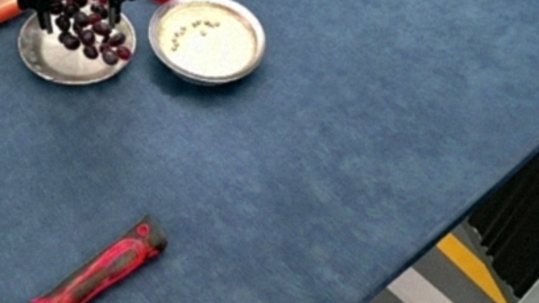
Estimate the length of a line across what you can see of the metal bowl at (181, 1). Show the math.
True size ≈ 13.8 cm
Edge pixels: (148, 39), (266, 39)
Size in pixels = 266 - 148 = 118 px
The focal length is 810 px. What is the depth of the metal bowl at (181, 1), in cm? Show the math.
Distance = focal length · true size / size in pixels = 810 · 13.8 / 118 = 94.7 cm
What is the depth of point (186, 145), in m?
0.900
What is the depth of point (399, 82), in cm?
97.6
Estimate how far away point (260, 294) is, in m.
0.795
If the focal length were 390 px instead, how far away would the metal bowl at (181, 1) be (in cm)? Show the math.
Distance = focal length · true size / size in pixels = 390 · 13.8 / 118 = 45.6 cm
